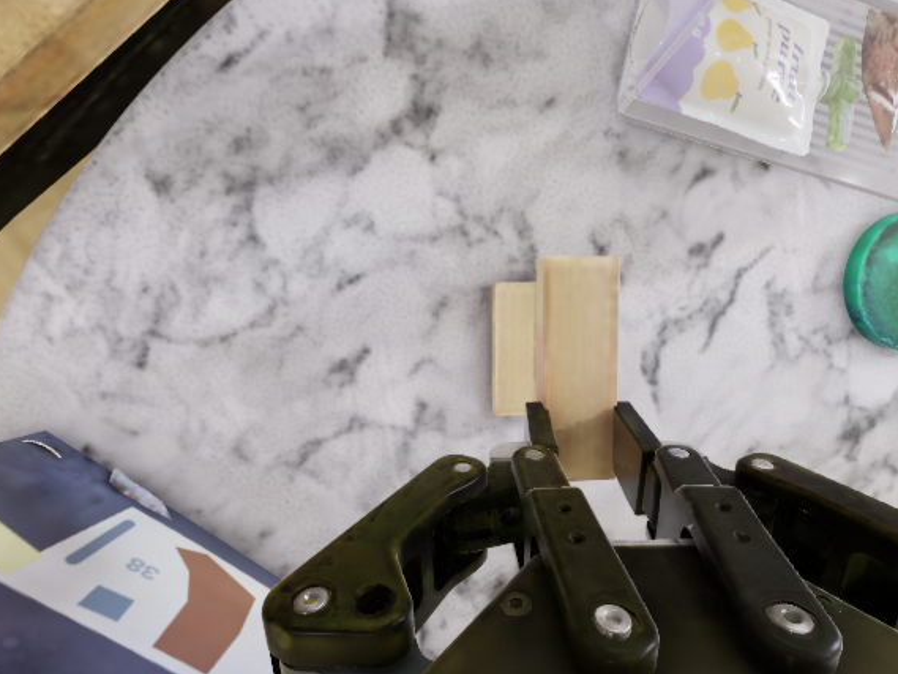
To line up with the green lid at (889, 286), the gripper must shift right.
In the gripper's forward direction, the gap from the tips to the green lid measures 14 cm.
In the camera picture, the vertical way to aim at the green lid is up.
